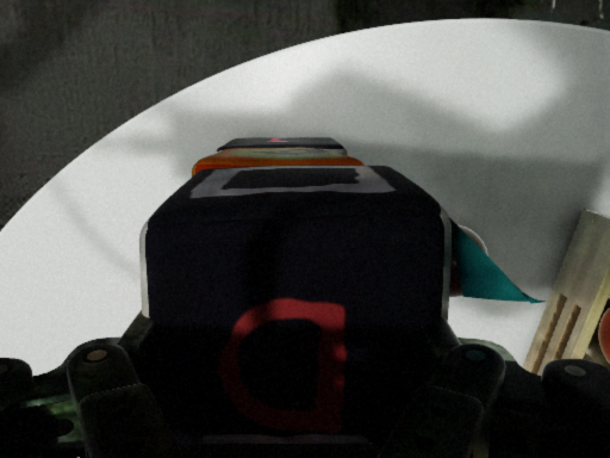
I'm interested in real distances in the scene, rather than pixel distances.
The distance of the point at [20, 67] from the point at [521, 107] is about 105.5 centimeters.
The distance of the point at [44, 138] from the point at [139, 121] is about 86.5 centimeters.
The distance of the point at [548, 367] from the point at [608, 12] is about 119.8 centimeters.
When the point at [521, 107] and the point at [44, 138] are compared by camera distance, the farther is the point at [44, 138].
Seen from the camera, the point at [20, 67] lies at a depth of 106.6 centimeters.
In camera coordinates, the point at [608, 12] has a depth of 104.5 centimeters.
